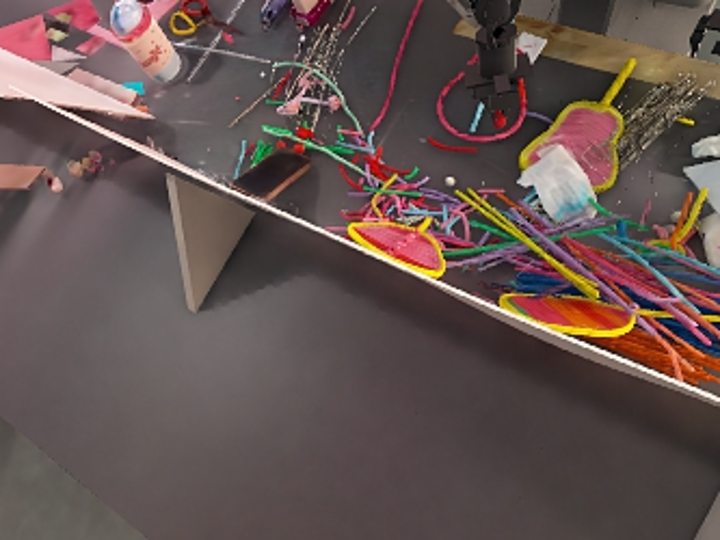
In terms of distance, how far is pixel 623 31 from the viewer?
5.854 ft

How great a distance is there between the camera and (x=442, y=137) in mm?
1250

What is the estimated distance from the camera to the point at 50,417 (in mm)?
1207

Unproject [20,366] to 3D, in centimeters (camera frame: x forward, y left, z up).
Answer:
(125.6, 74.4, -21.2)

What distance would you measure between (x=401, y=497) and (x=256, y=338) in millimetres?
385

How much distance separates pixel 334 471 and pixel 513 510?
288 millimetres

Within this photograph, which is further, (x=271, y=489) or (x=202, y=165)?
(x=202, y=165)

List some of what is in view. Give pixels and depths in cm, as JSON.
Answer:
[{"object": "crumpled white tissue", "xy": [565, 184], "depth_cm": 114.9}, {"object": "cream cylindrical container", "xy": [163, 59], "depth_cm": 135.5}]

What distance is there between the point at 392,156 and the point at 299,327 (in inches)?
14.85

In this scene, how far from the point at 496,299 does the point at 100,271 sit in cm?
80.8

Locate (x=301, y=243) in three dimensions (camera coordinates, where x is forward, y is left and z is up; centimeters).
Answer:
(123.2, 12.1, 5.1)

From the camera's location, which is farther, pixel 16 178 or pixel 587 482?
pixel 16 178

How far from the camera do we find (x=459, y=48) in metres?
1.302

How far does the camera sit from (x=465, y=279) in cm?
115.7

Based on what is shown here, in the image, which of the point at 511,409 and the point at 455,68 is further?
the point at 455,68

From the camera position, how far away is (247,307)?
1.209m

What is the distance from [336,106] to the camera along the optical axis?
50.78 inches

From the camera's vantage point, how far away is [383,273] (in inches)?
46.68
